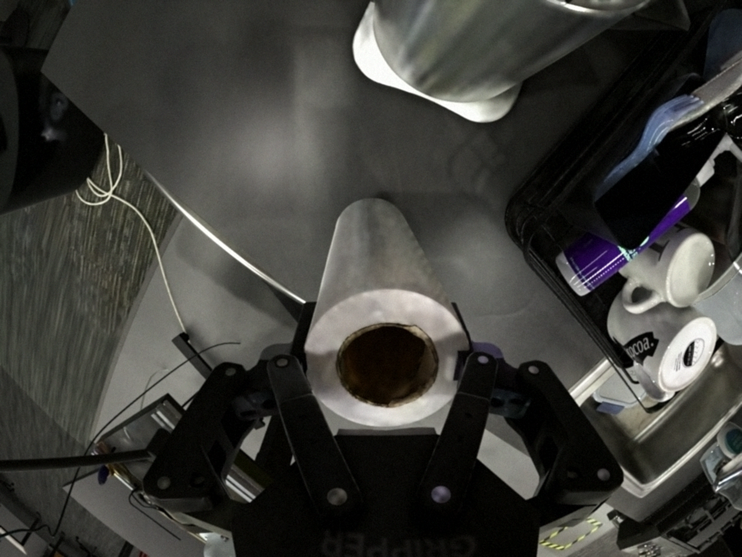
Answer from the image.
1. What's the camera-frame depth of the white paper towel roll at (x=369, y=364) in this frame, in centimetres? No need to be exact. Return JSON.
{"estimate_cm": 16}
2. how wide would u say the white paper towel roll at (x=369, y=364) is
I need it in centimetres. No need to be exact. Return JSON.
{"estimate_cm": 6}
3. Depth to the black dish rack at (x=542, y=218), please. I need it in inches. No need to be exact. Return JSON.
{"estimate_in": 9}
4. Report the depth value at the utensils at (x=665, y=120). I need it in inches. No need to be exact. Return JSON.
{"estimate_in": 7}
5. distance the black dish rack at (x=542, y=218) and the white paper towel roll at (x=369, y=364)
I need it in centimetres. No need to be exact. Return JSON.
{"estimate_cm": 16}
